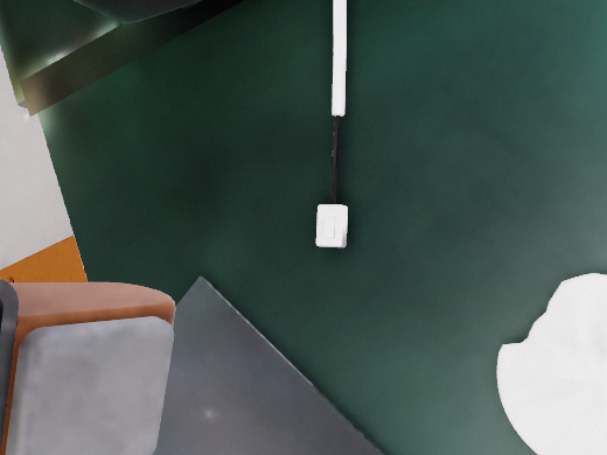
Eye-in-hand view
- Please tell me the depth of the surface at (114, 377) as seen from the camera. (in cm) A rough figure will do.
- ~10 cm
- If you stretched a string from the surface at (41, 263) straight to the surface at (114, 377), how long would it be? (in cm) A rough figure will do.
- ~93 cm
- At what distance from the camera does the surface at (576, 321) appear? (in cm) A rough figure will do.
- ~28 cm
